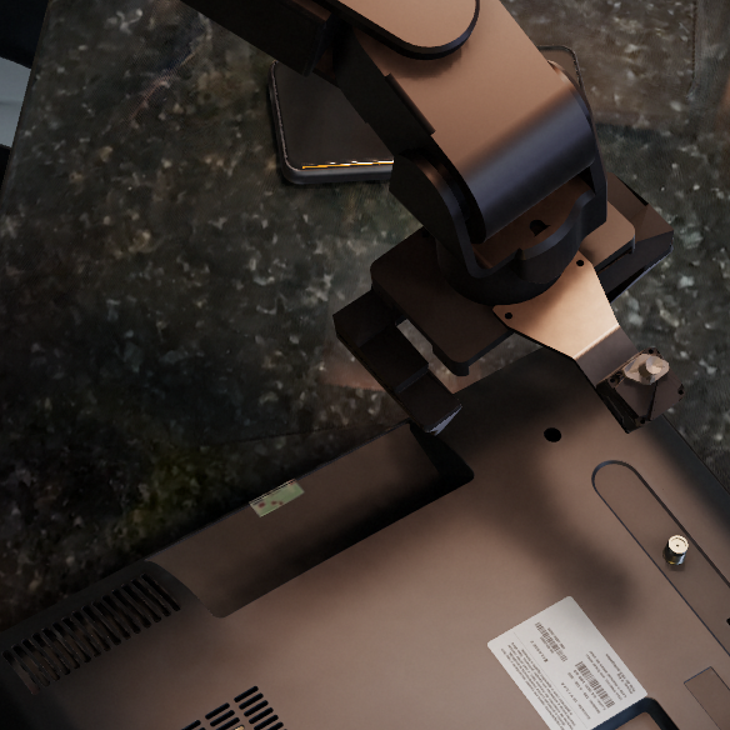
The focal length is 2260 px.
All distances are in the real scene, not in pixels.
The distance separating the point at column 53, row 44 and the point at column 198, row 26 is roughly 79mm.
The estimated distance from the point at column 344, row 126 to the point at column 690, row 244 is 191mm.
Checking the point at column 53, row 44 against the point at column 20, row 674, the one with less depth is the point at column 20, row 674.
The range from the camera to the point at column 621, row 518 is 1030mm.
